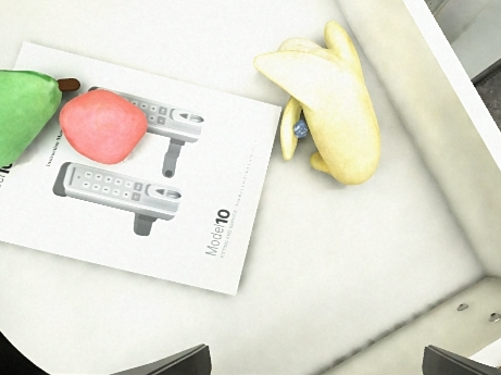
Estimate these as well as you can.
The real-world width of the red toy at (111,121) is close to 5.3 centimeters.
